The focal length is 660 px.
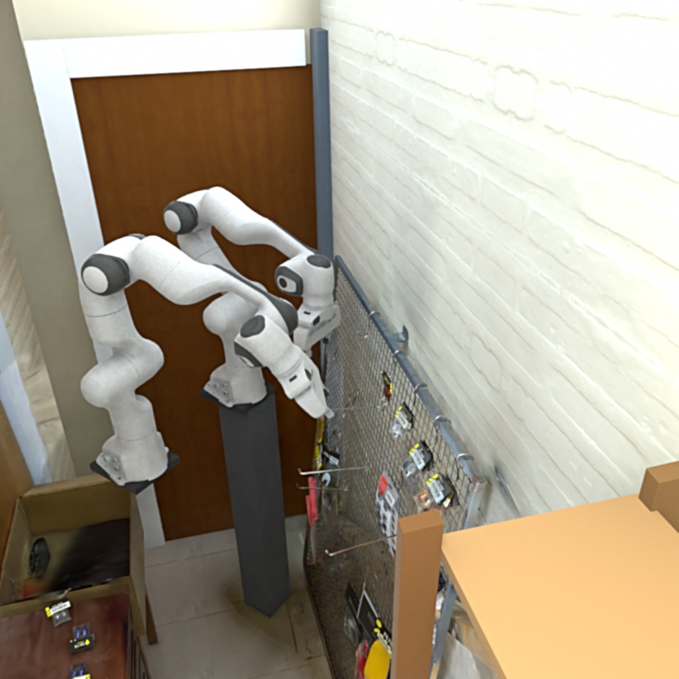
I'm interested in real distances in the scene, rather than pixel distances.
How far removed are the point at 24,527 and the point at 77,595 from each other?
18.80 inches

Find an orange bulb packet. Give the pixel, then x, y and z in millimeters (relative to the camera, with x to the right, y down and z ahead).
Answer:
[423, 500], at (171, 330, 1355)

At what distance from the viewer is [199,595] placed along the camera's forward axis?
285.1cm

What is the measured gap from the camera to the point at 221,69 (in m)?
2.203

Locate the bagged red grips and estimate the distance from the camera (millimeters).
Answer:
[313,502], 2458 millimeters

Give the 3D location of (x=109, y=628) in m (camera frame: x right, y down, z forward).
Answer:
(-0.601, 0.754, 1.732)

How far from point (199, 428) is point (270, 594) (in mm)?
747

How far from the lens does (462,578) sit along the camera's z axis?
0.677m

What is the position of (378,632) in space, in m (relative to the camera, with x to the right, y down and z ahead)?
(0.106, 0.802, 1.817)

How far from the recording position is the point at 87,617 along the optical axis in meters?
1.763

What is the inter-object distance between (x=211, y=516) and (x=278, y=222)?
1.455 metres

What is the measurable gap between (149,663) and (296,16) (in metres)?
2.436

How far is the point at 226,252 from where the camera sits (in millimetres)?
2510

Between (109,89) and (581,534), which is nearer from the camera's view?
(581,534)

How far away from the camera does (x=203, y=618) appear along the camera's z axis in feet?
9.020

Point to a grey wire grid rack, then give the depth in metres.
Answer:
(445, 431), 1.411 metres

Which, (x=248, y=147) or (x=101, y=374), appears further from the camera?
(x=248, y=147)

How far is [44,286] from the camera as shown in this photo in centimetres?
281.1

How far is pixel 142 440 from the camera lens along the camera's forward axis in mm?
1872
